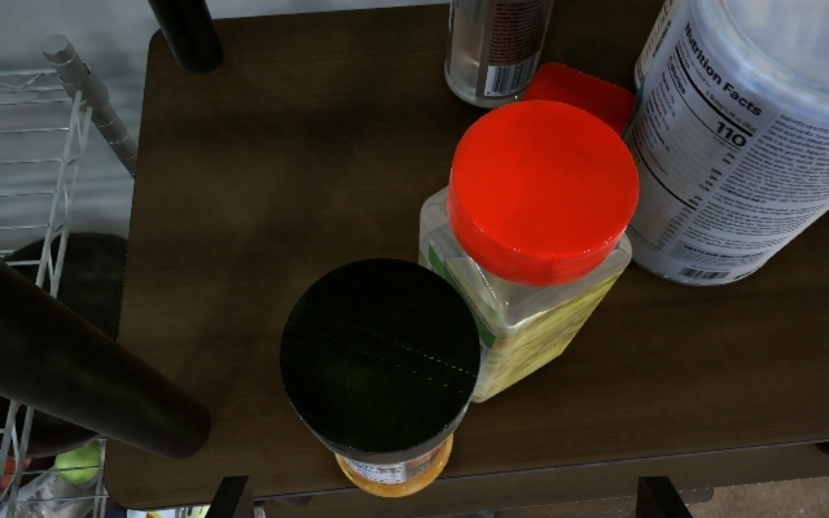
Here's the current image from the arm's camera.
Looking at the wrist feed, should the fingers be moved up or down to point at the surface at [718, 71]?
up
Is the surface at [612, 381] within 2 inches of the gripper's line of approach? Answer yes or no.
no
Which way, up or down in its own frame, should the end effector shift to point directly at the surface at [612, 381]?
down
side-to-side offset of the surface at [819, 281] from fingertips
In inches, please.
8.1 inches right
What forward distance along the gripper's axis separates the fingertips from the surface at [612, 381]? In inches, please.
5.6 inches
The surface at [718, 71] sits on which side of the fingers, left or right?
right
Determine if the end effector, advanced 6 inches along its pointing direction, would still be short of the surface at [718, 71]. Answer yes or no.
no
